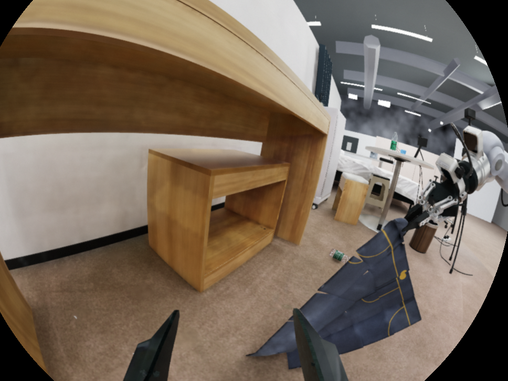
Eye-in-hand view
What 3D move, in the hand's own frame, puts the fingertips on the denim trousers at x=383, y=306?

32.6 centimeters right; 23.3 centimeters down; 12.7 centimeters forward

What 3D move, in the hand's own frame, puts the fingertips on the spot at pixel x=209, y=59?

3.8 centimeters left; 21.6 centimeters up; 16.5 centimeters forward

What 3D move, in the hand's own frame, puts the fingertips on the spot at pixel x=379, y=320?

32.2 centimeters right; 26.8 centimeters down; 11.3 centimeters forward

What 3D move, in the hand's own frame, puts the fingertips on the spot at pixel x=276, y=340?

8.8 centimeters right; 33.3 centimeters down; 16.5 centimeters forward

